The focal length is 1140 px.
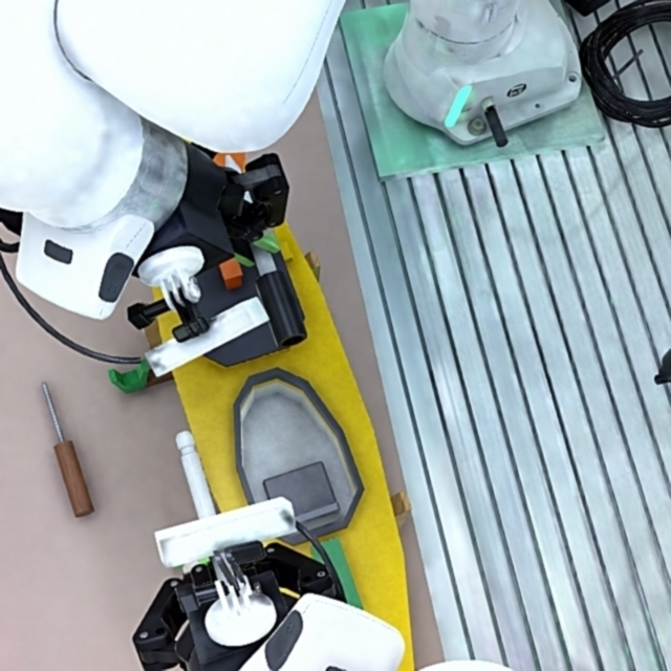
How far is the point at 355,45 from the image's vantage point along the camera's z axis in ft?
4.368

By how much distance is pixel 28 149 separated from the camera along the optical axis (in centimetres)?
55.6

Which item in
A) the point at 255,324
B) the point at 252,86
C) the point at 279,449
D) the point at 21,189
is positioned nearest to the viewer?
the point at 252,86

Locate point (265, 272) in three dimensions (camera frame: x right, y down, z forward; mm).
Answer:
(-51, -47, 838)

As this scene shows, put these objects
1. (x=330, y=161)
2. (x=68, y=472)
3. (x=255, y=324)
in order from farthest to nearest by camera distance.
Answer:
(x=330, y=161) > (x=68, y=472) > (x=255, y=324)

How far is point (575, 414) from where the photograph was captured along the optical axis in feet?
3.957

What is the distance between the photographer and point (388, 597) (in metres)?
0.857

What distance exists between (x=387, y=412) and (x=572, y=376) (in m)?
0.271

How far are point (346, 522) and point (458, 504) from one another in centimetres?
32.5

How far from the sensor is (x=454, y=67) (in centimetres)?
119.7

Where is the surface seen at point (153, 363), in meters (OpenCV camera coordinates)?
(-0.111, 0.017, 0.694)

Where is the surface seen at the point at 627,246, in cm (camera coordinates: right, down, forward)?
(32.6, -9.9, 127.5)

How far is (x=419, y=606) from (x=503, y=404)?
0.956 feet

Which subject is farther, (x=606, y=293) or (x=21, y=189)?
(x=606, y=293)

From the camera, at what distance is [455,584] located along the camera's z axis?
114.3 centimetres

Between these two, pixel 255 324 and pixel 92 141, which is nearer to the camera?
pixel 92 141

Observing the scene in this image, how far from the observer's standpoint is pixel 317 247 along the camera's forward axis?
110.0 centimetres

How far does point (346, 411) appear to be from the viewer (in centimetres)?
90.5

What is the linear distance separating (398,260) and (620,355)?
26.1 cm

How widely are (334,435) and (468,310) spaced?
1.247 feet

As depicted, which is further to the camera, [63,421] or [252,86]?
[63,421]

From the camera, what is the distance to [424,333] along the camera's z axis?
1229 millimetres

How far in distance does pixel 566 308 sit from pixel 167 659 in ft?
2.259
